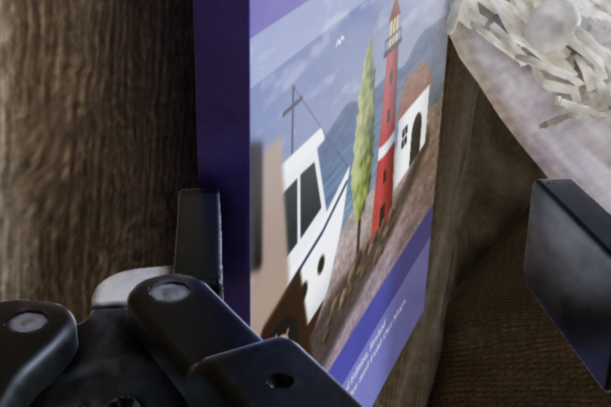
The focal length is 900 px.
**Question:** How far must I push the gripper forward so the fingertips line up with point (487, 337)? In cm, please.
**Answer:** 22.5

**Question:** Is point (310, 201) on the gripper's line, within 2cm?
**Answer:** yes

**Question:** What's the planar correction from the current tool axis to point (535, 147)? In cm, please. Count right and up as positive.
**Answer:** +8.1, -3.0

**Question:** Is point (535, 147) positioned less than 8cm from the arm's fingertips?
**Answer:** no

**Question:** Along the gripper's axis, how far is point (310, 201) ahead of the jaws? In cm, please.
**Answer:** 2.1

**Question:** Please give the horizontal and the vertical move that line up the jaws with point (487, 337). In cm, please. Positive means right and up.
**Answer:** +11.0, -16.6

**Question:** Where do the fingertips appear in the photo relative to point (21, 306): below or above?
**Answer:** above

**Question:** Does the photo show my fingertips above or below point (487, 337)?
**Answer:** above

